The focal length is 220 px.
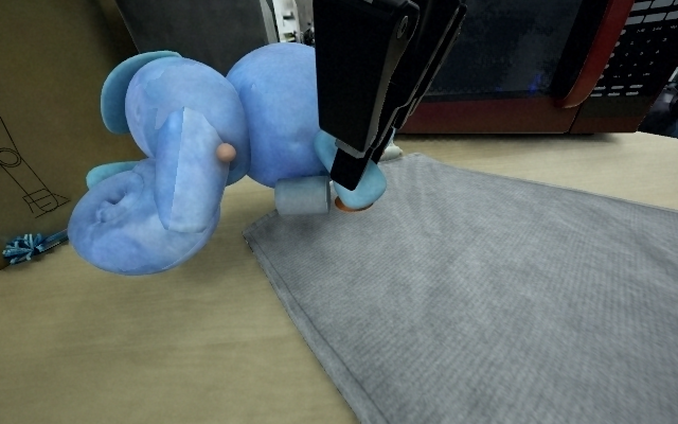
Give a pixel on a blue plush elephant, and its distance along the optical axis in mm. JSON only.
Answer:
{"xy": [286, 151], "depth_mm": 157}

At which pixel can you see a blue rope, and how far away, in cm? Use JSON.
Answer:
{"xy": [43, 245], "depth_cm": 26.7}

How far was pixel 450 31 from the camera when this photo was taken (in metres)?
0.108

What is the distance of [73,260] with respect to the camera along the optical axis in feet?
0.844

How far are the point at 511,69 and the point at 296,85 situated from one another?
485 millimetres

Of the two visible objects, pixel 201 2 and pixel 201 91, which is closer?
pixel 201 91

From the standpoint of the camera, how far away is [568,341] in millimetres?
138

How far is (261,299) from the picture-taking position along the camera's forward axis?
188 millimetres

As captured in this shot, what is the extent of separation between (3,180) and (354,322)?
0.424 metres

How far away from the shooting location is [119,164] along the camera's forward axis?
0.165m

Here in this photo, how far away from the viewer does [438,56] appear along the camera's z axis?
11.7cm

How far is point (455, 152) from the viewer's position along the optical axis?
455mm

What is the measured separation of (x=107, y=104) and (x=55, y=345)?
186 millimetres

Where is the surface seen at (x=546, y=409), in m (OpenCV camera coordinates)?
(0.106, 0.101, 0.112)

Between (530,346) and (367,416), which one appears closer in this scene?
(367,416)

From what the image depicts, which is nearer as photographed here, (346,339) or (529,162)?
(346,339)

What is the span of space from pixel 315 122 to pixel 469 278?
0.577ft

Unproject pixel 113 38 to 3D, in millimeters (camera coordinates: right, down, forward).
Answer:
(-398, -307, 390)

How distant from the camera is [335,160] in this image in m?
0.149
